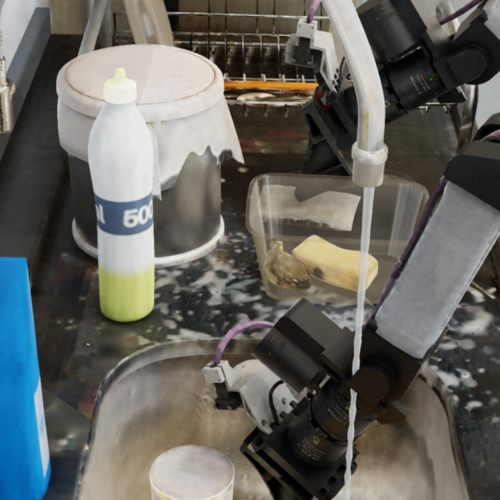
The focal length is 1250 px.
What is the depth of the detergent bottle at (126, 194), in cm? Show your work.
Physical span ≈ 5.6 cm
Opposite edges: (94, 196), (152, 193)
Apparent span = √((152 − 94)² + (196 − 193)²) = 58 px
Distance from the camera = focal length × physical span / apparent span = 1250 × 5.6 / 58 = 120.7 cm
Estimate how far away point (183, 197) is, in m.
1.330
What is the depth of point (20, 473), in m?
1.014
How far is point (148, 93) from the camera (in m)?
1.281
